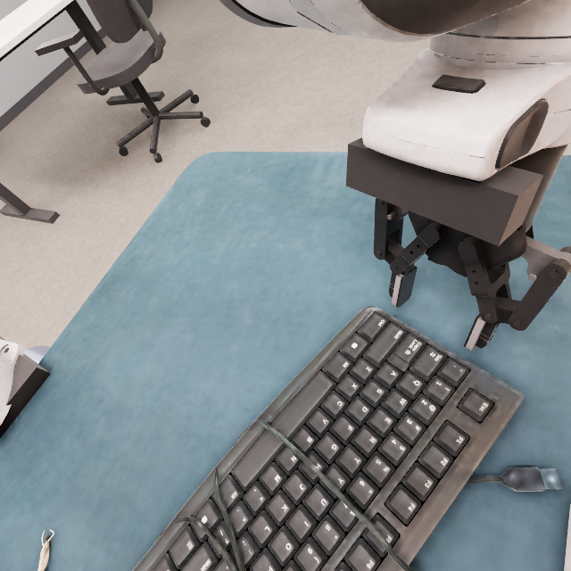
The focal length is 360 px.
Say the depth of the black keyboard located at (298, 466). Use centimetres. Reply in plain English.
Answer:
The camera is separated from the black keyboard located at (298, 466) by 29.3 cm.
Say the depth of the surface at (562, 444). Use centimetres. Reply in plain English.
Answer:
The z-distance from the camera to the surface at (562, 444) is 25.6 cm.
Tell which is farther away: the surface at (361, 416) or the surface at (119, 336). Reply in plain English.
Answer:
Between the surface at (361, 416) and the surface at (119, 336), the one lying at greater depth is the surface at (119, 336).
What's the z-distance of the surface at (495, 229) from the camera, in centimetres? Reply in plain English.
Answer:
The surface at (495, 229) sits 16.0 cm from the camera.
